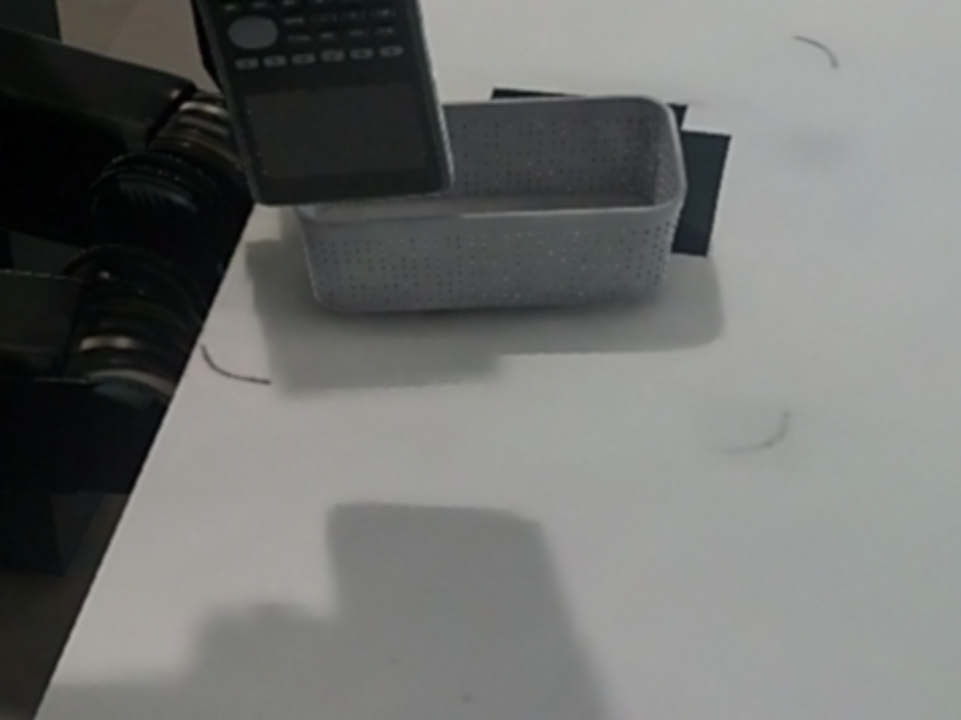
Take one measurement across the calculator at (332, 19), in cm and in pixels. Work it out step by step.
Real size ~ 9.0 cm
Edges: (209, 44), (420, 2)
Apparent size = sqrt((420 - 209)**2 + (44 - 2)**2) = 215 px
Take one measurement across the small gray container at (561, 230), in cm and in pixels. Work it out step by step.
Real size ~ 18.7 cm
Edges: (294, 211), (684, 195)
Apparent size = sqrt((684 - 294)**2 + (211 - 195)**2) = 390 px
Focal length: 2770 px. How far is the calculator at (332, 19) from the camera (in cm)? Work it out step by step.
Distance = focal length * real size / apparent size = 2770 * 9.0 / 215 = 116.0 cm
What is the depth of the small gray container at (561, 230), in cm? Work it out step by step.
Distance = focal length * real size / apparent size = 2770 * 18.7 / 390 = 132.8 cm
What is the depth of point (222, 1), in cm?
111.6
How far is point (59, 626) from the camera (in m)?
2.249
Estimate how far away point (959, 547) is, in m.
1.188
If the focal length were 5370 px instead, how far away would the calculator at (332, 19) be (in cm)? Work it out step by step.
Distance = focal length * real size / apparent size = 5370 * 9.0 / 215 = 224.8 cm
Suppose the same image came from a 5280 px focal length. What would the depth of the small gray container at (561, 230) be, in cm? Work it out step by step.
Distance = focal length * real size / apparent size = 5280 * 18.7 / 390 = 253.2 cm
